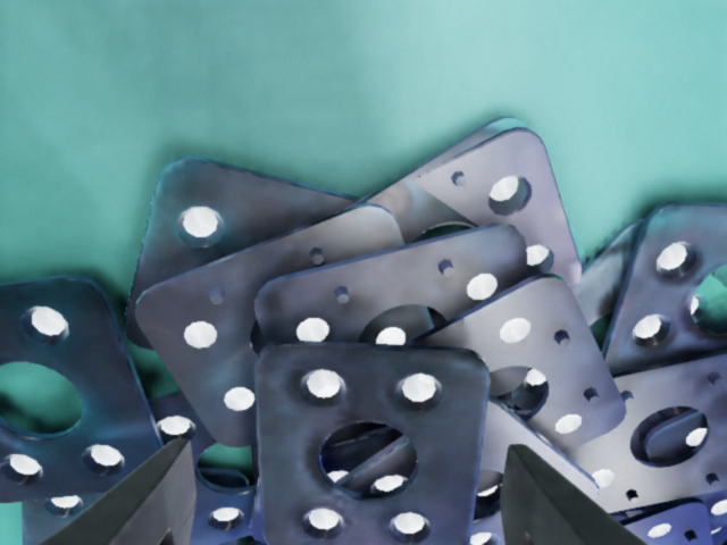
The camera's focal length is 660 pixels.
how far away is pixel (186,290) from the camera in this shot
(in inches) No need to be exact. Just the number.

5

Depth of pixel (618,265) from the viewer? (in inches) No need to be exact. Just the number.

6

Where along the depth axis is pixel (273,432), counting from the camera? (in inches) No need to be exact. Just the number.

5

What's the distance to pixel (344,468) from the camera position? (in inches) No need to be exact. Just the number.

6

Need depth of pixel (452,279) from the camera. (in inches) No need to be exact. Just the number.

5

